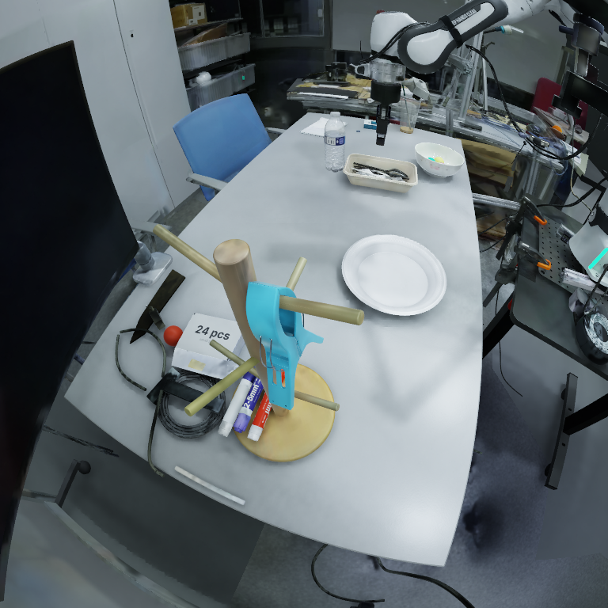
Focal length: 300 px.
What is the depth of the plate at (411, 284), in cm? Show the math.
Actual size ≈ 22.2 cm
Edges: (343, 257), (444, 291)
Size in the image = √((444 - 343)² + (291 - 257)²) = 107 px
Distance = focal length · actual size / size in the image = 300 · 22.2 / 107 = 62.2 cm
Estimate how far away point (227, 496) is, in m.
0.372
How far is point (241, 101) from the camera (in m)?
1.145
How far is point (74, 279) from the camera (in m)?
0.327
